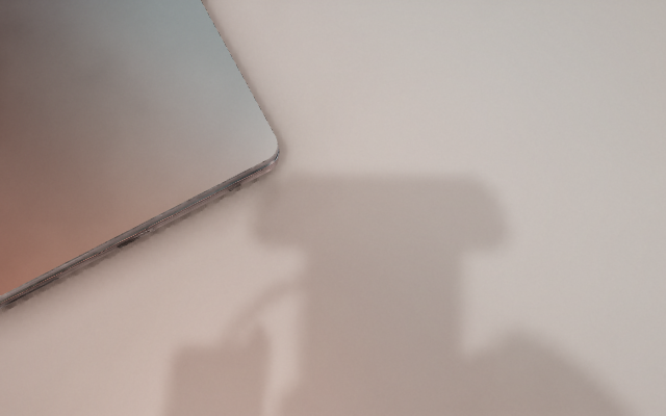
Quick one: depth of pixel (x=103, y=319)? Roughly 0.249 m.
Pixel (x=191, y=363) — depth? Roughly 0.248 m.
Say whether pixel (x=459, y=84) is located less than 0.4 m from the camera that shot this. Yes.
Can you tell how far pixel (x=172, y=291) is from the camera? Roughly 0.252 m.
Find the distance between pixel (x=453, y=223) and the camera. Roughly 0.262 m.
If you stretched a string from pixel (x=172, y=291) straight to pixel (x=453, y=223), how long would it be? Roughly 0.104 m.
Estimate the distance from the camera to pixel (x=460, y=5). Roughly 0.278 m.
